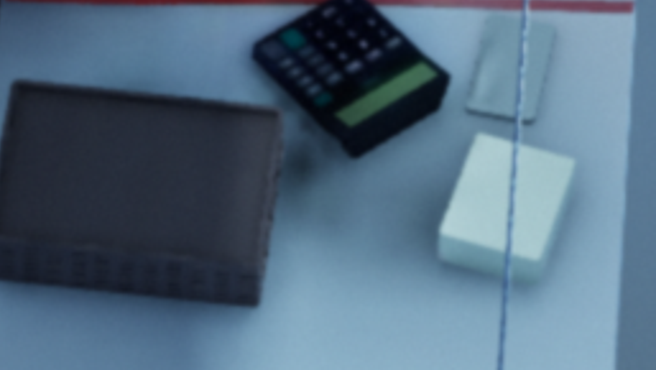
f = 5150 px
### Let me know the depth of pixel (613, 289). (in m)
4.37 meters

### is the black calculator at (340, 59) closer than 3 meters to the camera
Write 1 for yes and 0 for no.
0

### Distance of pixel (613, 289) relative to pixel (639, 24), in m?
1.50 meters

